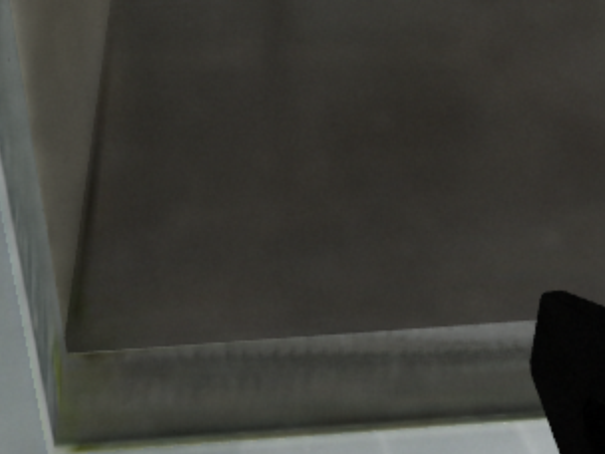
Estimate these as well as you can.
**Which one is closer up, the point at [442, 102] or the point at [162, 22]?**
The point at [442, 102]

**Estimate the camera's range to the point at [287, 100]. (in cm)**
Around 42.2 cm

**Say the depth of the point at [442, 218]. (in cm)**
Around 32.7 cm

**Of the two, the point at [90, 261] and the point at [420, 62], which one is farther back?**
The point at [420, 62]

**Range to the point at [578, 120]? (in cm)**
Around 40.1 cm

